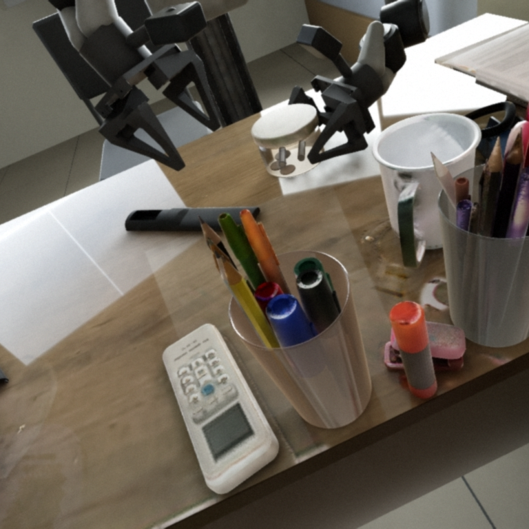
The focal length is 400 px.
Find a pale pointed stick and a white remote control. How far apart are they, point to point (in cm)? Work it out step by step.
Pale pointed stick: pixel (442, 175), depth ~ 23.5 cm
White remote control: pixel (234, 439), depth ~ 28.1 cm
Offset across the image ~ 22.0 cm
Depth offset = 28.1 - 23.5 = 4.6 cm
Distance = sqrt(offset across the image**2 + depth offset**2) = sqrt(22.0**2 + 4.6**2) = 22.5 cm
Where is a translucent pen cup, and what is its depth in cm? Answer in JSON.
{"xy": [521, 277], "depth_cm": 23.2}
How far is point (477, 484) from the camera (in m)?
0.874
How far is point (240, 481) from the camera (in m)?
0.272
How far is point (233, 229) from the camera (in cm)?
20.6
